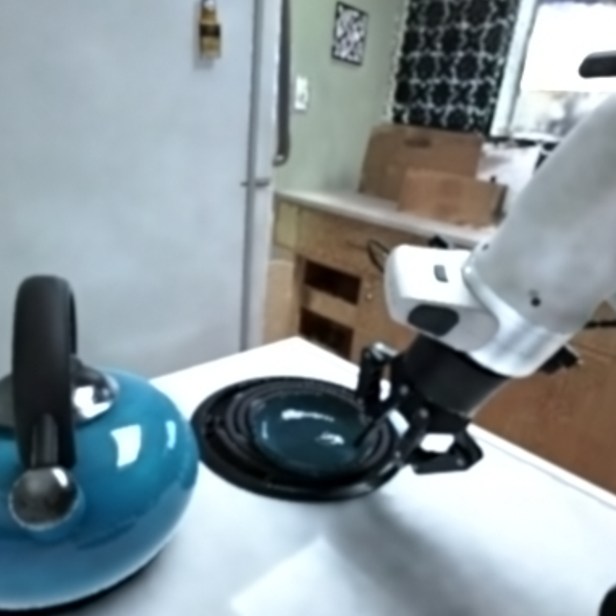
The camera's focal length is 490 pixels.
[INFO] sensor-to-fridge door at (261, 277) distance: 1.001 meters
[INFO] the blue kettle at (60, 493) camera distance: 0.243 meters
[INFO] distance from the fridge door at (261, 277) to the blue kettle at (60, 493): 0.773 meters
